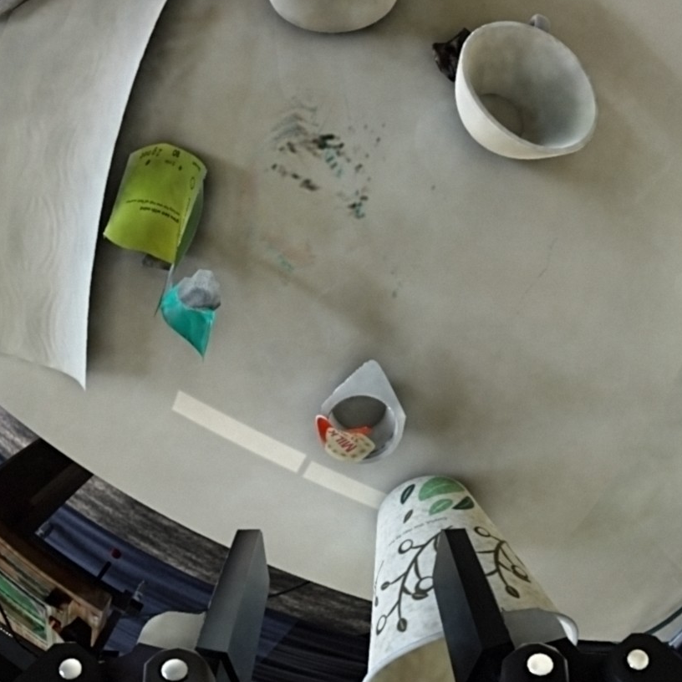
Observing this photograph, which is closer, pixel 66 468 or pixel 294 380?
pixel 294 380

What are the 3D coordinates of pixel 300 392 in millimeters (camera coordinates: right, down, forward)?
(-21, 26, 192)

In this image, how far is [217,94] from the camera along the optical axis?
0.527 feet

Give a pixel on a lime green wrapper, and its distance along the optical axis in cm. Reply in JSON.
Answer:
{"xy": [156, 172], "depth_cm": 15.7}

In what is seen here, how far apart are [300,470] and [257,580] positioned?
12.9 cm

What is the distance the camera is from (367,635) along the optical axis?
134.0 cm

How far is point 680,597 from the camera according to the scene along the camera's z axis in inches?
9.74

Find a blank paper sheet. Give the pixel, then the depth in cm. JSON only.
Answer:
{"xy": [44, 106], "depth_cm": 15.4}

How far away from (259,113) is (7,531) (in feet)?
2.346

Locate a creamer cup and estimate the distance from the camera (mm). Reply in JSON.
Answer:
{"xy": [371, 424], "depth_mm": 194}

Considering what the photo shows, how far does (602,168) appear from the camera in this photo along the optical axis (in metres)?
0.166

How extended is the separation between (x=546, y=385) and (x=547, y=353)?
1.9 centimetres

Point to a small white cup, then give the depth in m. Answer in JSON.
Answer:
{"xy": [518, 113], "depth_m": 0.158}

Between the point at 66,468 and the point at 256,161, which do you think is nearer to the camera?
the point at 256,161

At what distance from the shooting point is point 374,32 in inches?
6.04

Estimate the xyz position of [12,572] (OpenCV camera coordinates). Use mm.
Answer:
(-534, 355, 359)

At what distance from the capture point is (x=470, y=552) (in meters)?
0.071

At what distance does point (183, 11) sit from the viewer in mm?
148

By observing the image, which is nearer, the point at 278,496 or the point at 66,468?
the point at 278,496

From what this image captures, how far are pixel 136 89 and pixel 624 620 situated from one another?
2.027 feet

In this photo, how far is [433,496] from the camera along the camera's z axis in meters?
0.177
